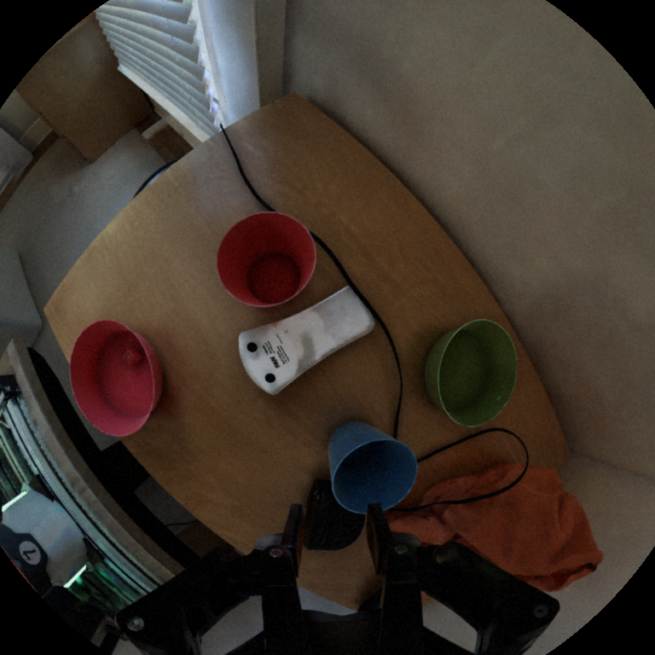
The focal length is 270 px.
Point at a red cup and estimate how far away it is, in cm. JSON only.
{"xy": [272, 243], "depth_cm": 25.5}
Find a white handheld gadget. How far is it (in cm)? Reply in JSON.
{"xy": [271, 350], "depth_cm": 23.6}
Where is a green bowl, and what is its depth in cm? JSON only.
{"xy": [472, 361], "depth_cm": 30.7}
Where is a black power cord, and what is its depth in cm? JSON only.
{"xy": [489, 495], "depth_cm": 19.5}
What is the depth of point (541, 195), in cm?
18.1
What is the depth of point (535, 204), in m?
0.195
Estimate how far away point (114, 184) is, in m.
0.929
